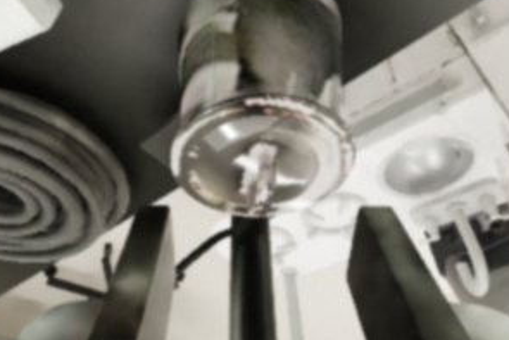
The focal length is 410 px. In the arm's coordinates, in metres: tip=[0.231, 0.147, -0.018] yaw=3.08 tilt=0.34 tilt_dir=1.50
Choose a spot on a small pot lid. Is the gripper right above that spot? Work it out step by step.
Small pot lid: at (278, 152)
Going straight down, the gripper lands at: (254, 153)
Offset right in the picture ≈ 0.006 m
Offset up in the picture ≈ 0.000 m
Picture right, in the arm's axes = (cos(yaw), sin(yaw)) = (cos(3.08), sin(3.08)) = (-0.998, 0.062)
Picture up, in the arm's axes = (-sin(yaw), cos(yaw)) = (-0.062, -0.998)
Move = offset right · picture right + offset up · picture up = 0.006 · (-0.998, 0.062) + 0.000 · (-0.062, -0.998) = (-0.006, 0.000) m
Target = tip + move = (0.231, 0.147) + (-0.006, 0.000) = (0.225, 0.147) m
Distance to move = √((-0.006)² + 0.000²) = 0.006 m
Lined up (within 0.02 m)? 0.006 < 0.02, so yes
